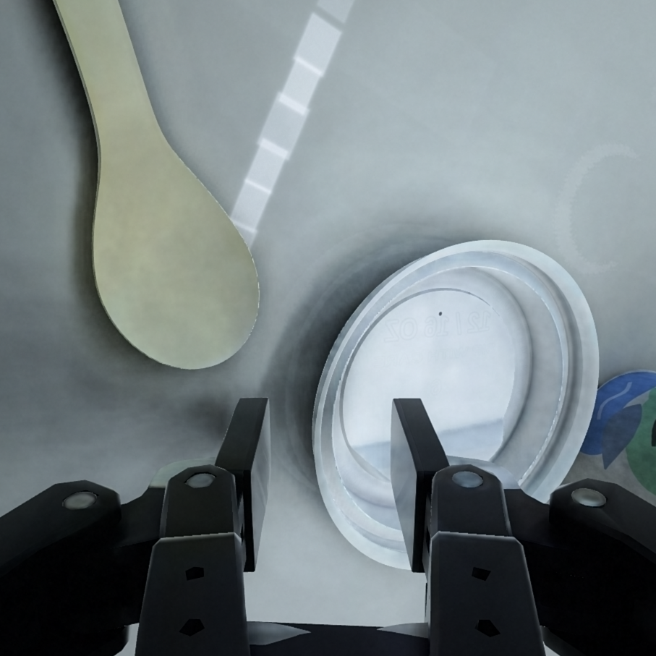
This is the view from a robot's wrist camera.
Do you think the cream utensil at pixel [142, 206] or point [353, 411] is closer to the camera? the cream utensil at pixel [142, 206]
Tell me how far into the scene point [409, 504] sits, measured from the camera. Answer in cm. approx. 12.3 centimeters
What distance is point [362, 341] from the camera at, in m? approx. 0.169 meters
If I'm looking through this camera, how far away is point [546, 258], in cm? approx. 16.8 centimeters
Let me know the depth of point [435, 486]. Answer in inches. approx. 4.1 inches
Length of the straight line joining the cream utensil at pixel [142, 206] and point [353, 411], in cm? approx. 7.8 centimeters
